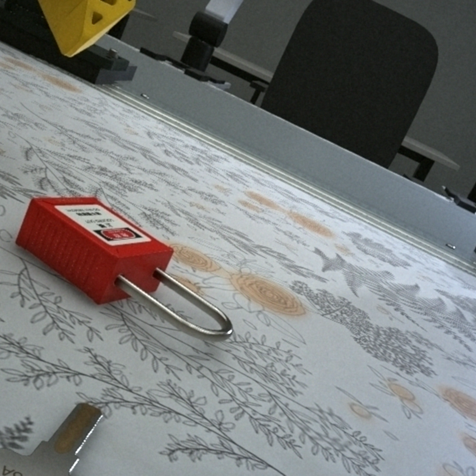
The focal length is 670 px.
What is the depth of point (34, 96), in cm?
51.2
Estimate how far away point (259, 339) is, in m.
0.277
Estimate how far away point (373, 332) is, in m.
0.346
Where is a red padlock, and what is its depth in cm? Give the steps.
Position in the image: (92, 231)
Endpoints: (28, 206), (228, 337)
Apparent span = √((228 − 28)² + (337 − 206)²) = 239 px
True span ≈ 9.0 cm
Depth = focal length × true span / apparent span = 670 × 9.0 / 239 = 25.2 cm
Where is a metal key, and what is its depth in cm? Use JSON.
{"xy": [68, 441], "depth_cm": 16.3}
